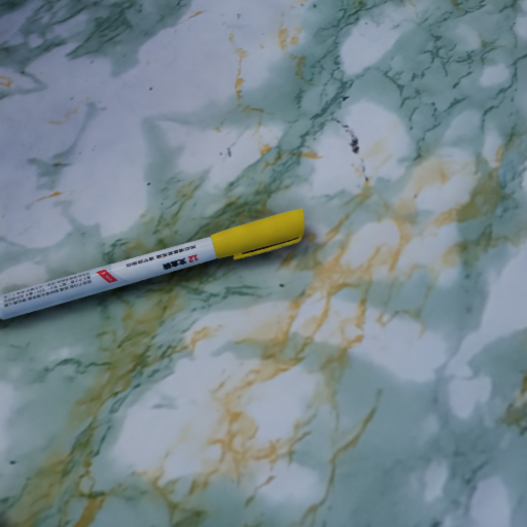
Can you estimate how long the yellow pen cap is, in centimetres? -> Roughly 4.0 centimeters.
What's the yellow pen cap's width, in centimetres? -> It's about 1.4 centimeters across.
Calculate the distance from the white pen at 105,279 to the yellow pen cap at 237,243. Answer in centimetres. -> roughly 5.7 centimeters
Report the depth value at the yellow pen cap. Answer in centimetres. -> The depth is 21.7 centimeters.
